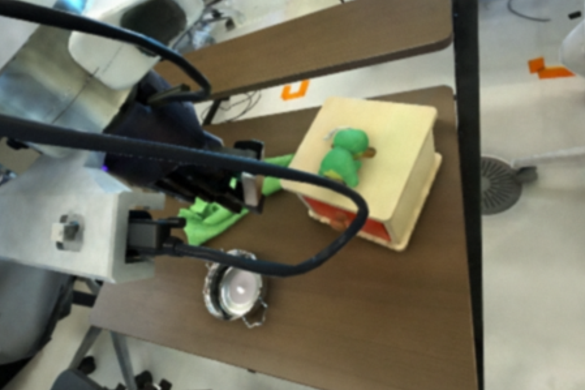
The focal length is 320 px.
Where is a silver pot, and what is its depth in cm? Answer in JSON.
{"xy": [224, 300], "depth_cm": 49.0}
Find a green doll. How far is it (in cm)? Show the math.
Position in the image: (334, 166)
Edges: (336, 178), (349, 128)
Apparent span = √((349 − 336)² + (178 − 128)²) = 52 px
True span ≈ 6.0 cm
Depth = focal length × true span ÷ apparent span = 320 × 6.0 ÷ 52 = 36.9 cm
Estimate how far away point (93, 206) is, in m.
0.133
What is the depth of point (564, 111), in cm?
106.7
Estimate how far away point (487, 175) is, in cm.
107.8
